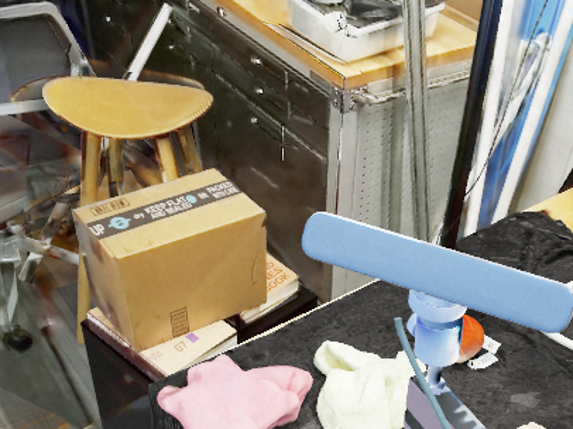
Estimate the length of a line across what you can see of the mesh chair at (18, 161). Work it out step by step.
Real size ≈ 100.9 cm
Endpoints: (18, 0), (18, 353)
Apparent size = 353 − 0 = 353 px
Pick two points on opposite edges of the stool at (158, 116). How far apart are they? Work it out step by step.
Real size ≈ 34.6 cm
Endpoints: (82, 139), (213, 100)
Apparent size = √((213 − 82)² + (139 − 100)²) = 137 px
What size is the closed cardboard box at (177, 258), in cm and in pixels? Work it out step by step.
Real size ≈ 40.3 cm
Endpoints: (89, 285), (265, 233)
Apparent size = √((265 − 89)² + (285 − 233)²) = 184 px
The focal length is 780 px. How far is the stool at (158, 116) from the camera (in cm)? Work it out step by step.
Distance = focal length × real size ÷ apparent size = 780 × 34.6 ÷ 137 = 197.0 cm
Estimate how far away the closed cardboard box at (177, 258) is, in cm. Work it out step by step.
Distance = focal length × real size ÷ apparent size = 780 × 40.3 ÷ 184 = 170.8 cm
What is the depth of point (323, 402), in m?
1.140
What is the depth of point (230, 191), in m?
1.715
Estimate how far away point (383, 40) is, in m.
1.941
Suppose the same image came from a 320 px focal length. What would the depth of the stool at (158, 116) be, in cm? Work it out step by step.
Distance = focal length × real size ÷ apparent size = 320 × 34.6 ÷ 137 = 80.8 cm
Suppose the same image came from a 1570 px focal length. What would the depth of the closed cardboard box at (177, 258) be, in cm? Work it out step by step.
Distance = focal length × real size ÷ apparent size = 1570 × 40.3 ÷ 184 = 343.9 cm
